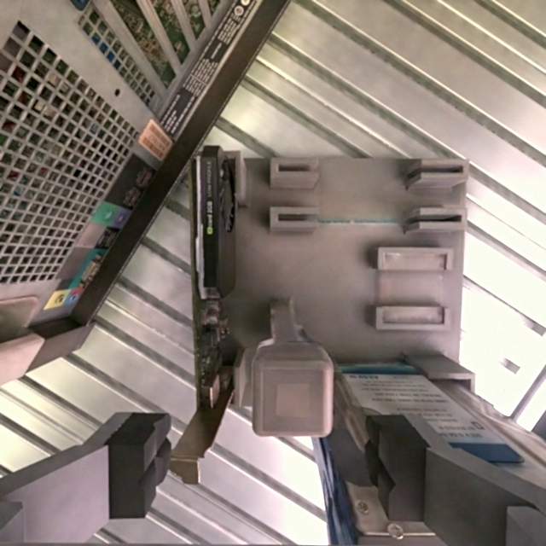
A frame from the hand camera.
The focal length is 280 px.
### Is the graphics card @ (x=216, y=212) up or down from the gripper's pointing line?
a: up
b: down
a: up

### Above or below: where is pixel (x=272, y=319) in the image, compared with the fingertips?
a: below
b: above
b: above

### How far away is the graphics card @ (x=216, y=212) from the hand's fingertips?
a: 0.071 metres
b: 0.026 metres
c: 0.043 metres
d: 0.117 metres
d: 0.117 metres

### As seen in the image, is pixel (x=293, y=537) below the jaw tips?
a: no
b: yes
b: yes

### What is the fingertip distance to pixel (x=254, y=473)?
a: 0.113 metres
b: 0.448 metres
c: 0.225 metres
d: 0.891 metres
c: 0.225 metres

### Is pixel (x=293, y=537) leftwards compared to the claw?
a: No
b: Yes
a: No

